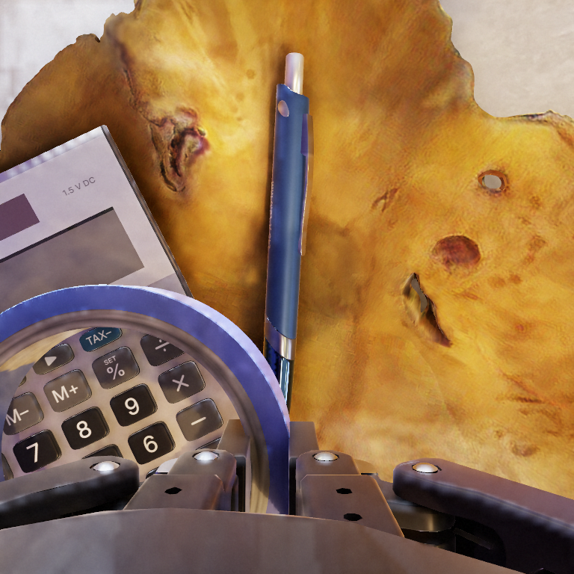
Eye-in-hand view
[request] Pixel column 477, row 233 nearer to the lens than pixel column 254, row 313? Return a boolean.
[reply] True
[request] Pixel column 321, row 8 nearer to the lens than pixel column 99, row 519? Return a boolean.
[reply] False
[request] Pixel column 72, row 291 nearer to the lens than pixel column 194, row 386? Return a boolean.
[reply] True
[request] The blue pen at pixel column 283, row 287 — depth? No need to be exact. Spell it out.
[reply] Seven inches
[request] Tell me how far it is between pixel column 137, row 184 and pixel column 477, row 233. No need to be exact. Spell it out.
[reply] Four inches
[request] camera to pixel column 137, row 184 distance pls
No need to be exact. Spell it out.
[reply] Seven inches
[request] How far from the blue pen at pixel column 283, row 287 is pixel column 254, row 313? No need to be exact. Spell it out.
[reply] One inch
